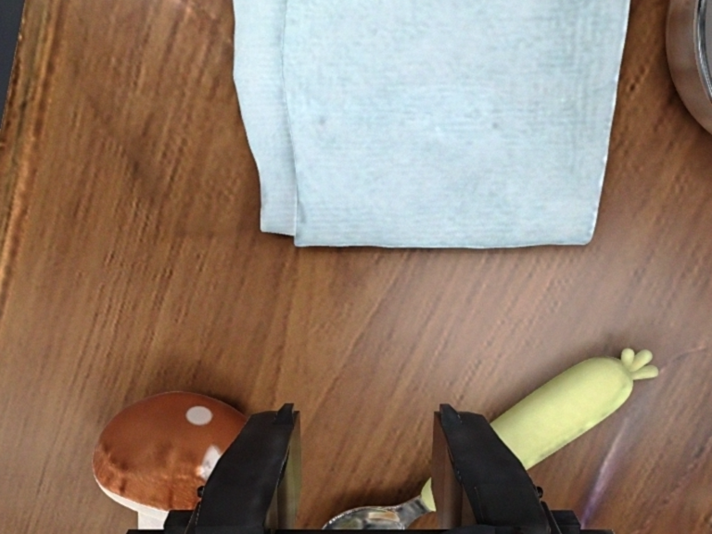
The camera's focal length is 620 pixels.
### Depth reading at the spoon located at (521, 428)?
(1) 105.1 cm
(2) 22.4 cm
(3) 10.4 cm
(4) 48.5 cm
(2)

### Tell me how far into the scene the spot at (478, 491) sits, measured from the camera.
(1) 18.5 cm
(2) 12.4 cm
(2)

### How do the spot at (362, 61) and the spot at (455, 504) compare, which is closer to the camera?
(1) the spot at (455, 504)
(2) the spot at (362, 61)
(1)

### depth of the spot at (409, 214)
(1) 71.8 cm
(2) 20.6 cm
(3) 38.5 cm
(2)

